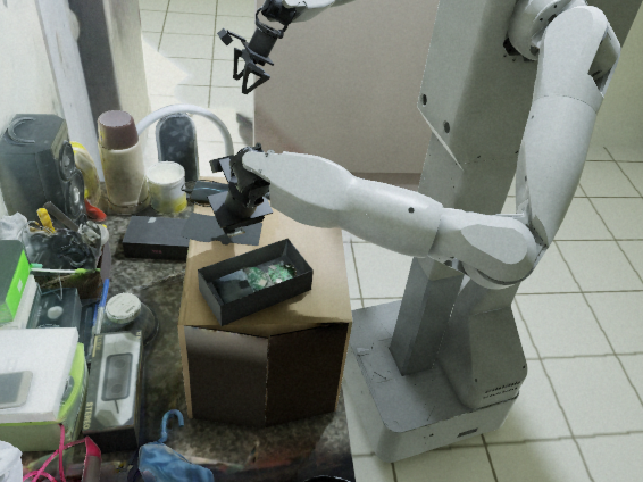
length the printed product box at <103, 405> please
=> 23.6 centimeters
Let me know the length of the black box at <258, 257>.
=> 19.5 centimeters
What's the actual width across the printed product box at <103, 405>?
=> 10.7 centimeters
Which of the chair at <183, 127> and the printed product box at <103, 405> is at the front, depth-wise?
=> The printed product box
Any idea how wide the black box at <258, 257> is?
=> 11.1 centimeters
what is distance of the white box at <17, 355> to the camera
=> 113.6 centimeters
